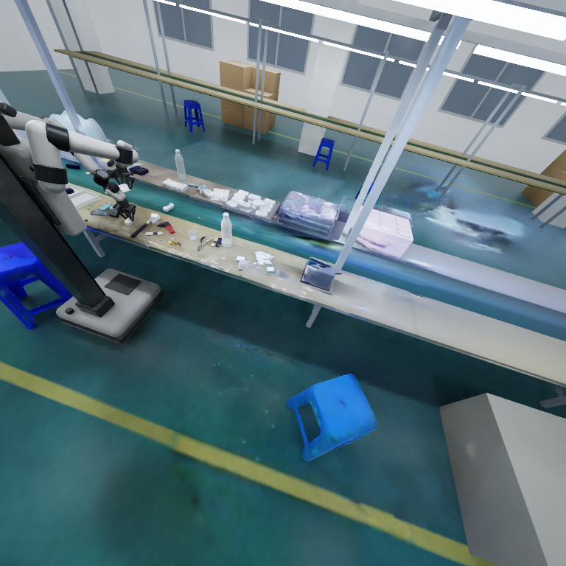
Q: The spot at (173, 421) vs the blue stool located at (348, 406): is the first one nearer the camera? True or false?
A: False.
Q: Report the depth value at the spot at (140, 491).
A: 1.11 m.
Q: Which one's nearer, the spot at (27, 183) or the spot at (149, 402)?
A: The spot at (27, 183).
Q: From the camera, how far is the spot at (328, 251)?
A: 1.52 m.
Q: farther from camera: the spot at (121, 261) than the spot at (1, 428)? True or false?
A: True.
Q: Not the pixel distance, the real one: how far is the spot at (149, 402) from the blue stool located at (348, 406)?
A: 1.22 m.
